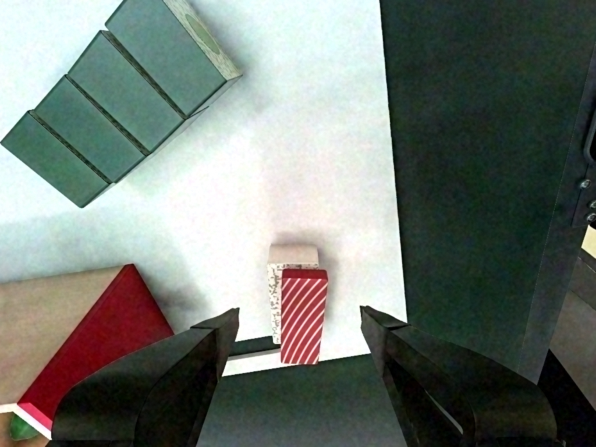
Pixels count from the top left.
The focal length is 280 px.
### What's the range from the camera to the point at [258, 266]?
Depth: 19.1 centimeters.

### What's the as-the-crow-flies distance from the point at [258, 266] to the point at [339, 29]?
About 14.0 centimeters, straight-line.

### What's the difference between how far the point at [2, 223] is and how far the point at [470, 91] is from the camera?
Roughly 3.2 centimeters.

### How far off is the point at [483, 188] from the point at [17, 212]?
About 27.8 centimeters.

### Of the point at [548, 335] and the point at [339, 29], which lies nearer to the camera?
the point at [339, 29]

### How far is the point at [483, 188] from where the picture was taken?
I'd estimate 16.8 centimeters.

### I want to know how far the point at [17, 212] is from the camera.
About 17.0 centimeters.

